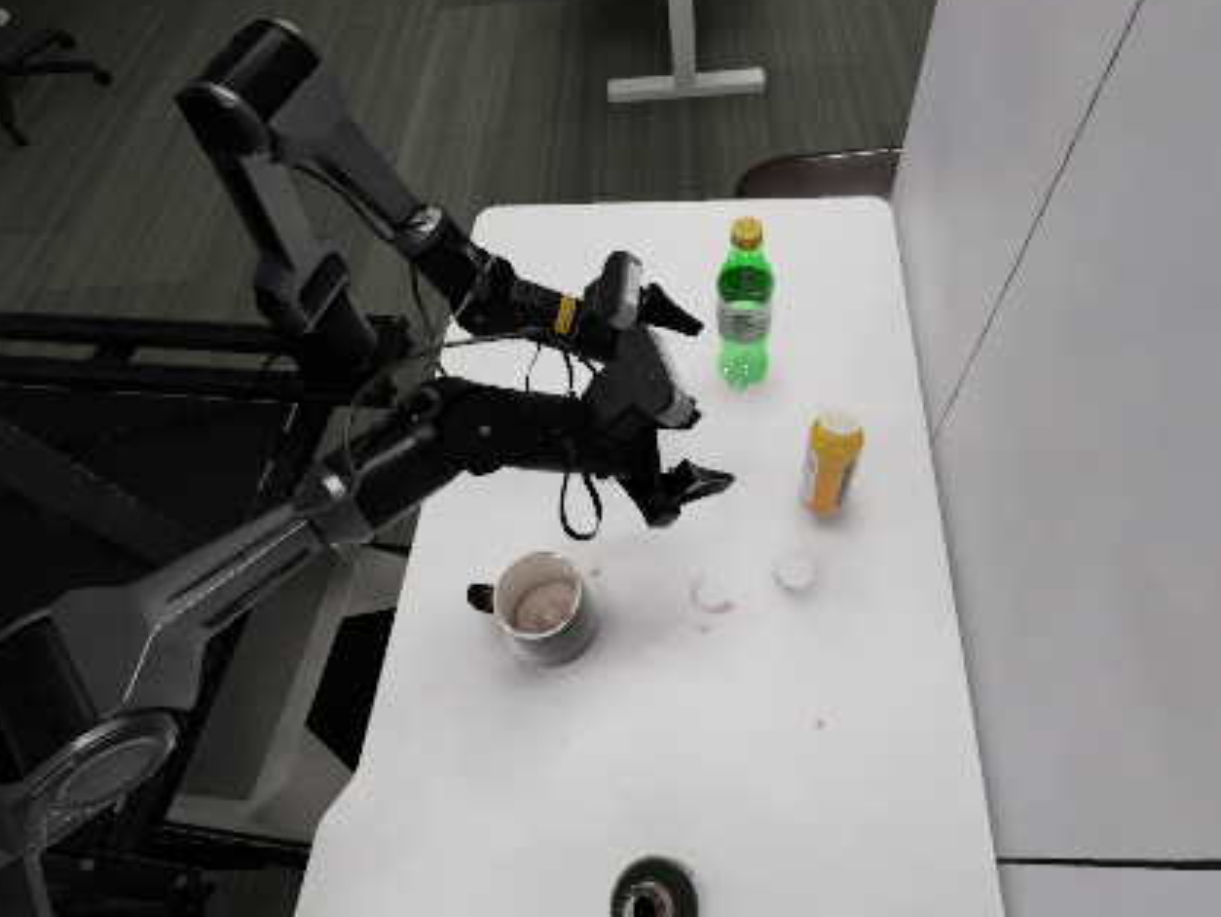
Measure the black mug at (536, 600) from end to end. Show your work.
True span ≈ 11.3 cm
Edges: (505, 569), (586, 651)
Span in the image = √((586 - 505)² + (651 - 569)²) = 115 px
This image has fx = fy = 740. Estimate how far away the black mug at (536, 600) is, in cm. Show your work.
Distance from the camera = focal length × true span / span in the image = 740 × 11.3 / 115 = 72.7 cm
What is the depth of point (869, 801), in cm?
65.5
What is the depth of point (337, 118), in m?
0.590
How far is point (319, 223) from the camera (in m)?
2.231
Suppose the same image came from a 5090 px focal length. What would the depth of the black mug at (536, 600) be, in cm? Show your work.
Distance from the camera = focal length × true span / span in the image = 5090 × 11.3 / 115 = 500.1 cm
